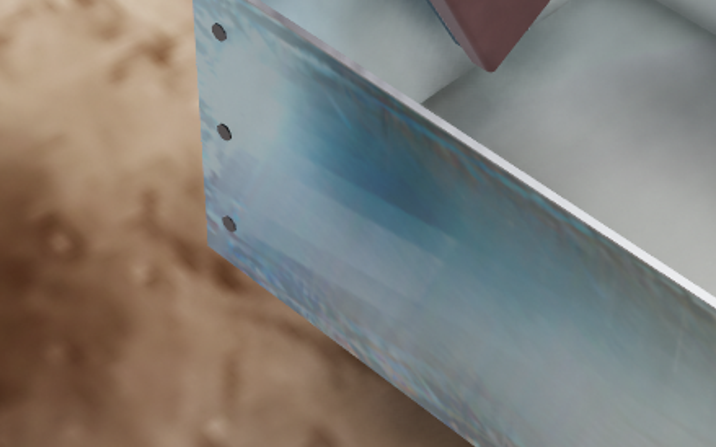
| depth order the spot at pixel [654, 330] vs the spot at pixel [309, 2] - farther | the spot at pixel [309, 2] |
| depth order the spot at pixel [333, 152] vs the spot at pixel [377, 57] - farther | the spot at pixel [377, 57] |
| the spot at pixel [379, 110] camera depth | 0.24 meters |
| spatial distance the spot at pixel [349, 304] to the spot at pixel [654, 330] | 0.06 meters |
